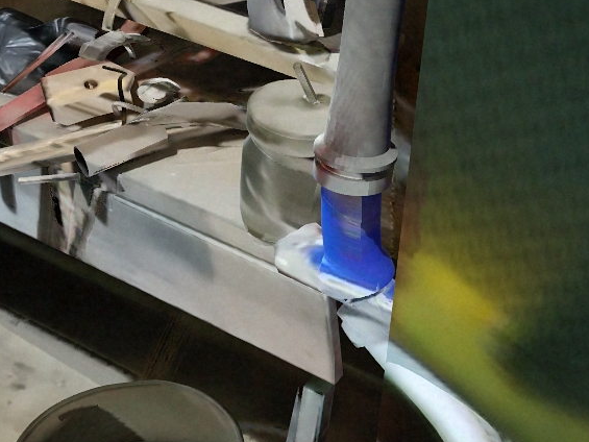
As the crow flies, the wooden stick seen at <52, 152> to the grey-beige tube seen at <104, 155> is 2.2 in.
Looking at the grey-beige tube seen at <104, 155> and the spot at <232, 437>, the camera sits closer to the grey-beige tube seen at <104, 155>.
Looking at the spot at <377, 94> and the wooden stick seen at <52, 152>, what sits nearer the lens is the spot at <377, 94>.
The z-distance from the camera to the spot at <130, 398> is 42.6 in.
With the spot at <367, 327> set to zero depth, the spot at <45, 140> sits at 8.7 in.
The straight-line distance between the spot at <130, 398> and the small round fitting seen at <163, 90> is 15.4 in.
The distance from the camera to the spot at <445, 398> is 23.3 in.
As far as I can tell, the small round fitting seen at <163, 90> is 33.0 in from the camera.
